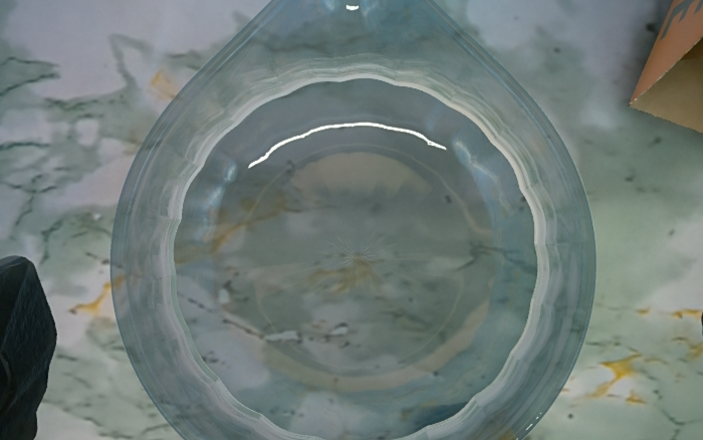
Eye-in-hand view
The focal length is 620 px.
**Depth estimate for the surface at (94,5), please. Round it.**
20 cm

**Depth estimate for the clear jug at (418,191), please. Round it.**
19 cm

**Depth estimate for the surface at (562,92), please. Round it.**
19 cm

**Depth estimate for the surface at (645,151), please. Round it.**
19 cm

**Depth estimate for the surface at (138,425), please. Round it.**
19 cm

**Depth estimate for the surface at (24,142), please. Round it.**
20 cm

